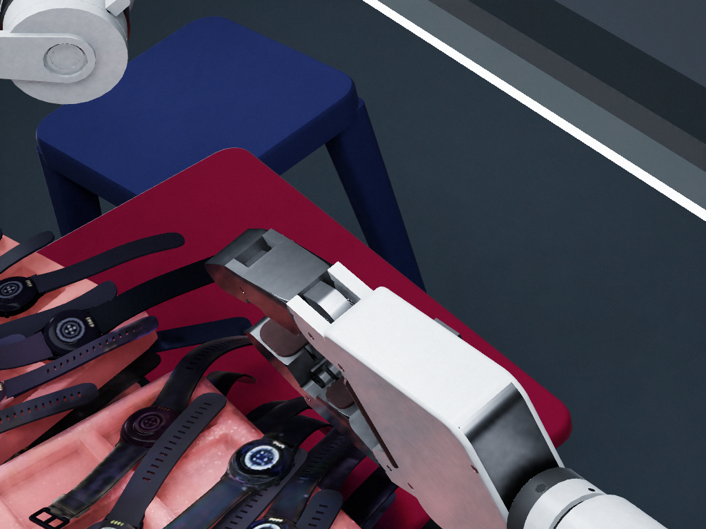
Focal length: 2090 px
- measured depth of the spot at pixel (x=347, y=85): 2409 mm
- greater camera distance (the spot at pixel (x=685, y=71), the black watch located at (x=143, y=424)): The black watch located at (x=143, y=424)
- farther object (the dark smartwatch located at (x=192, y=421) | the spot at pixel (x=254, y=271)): The dark smartwatch located at (x=192, y=421)
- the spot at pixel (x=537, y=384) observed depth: 1652 mm
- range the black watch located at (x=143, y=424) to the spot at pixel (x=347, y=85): 1080 mm
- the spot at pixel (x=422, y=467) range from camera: 1071 mm
